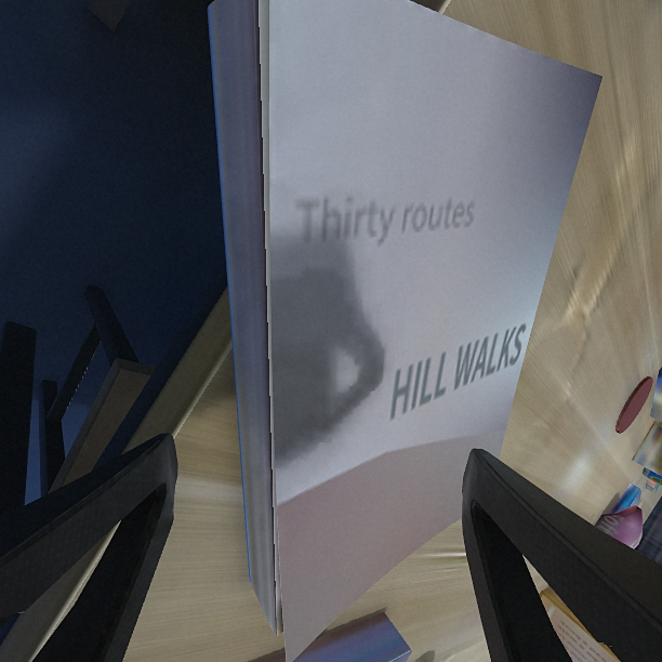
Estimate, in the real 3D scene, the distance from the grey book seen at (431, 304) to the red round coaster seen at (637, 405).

About 575 millimeters.

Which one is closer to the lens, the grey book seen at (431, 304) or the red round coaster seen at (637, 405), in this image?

The grey book.

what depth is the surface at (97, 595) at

About 75 millimeters.

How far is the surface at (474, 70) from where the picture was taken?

About 104 millimeters.

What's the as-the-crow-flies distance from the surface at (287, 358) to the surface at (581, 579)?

About 73 millimeters.

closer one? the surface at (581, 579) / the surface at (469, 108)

The surface at (581, 579).

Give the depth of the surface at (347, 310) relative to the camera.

About 109 millimeters.

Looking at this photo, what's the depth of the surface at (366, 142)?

About 91 millimeters.

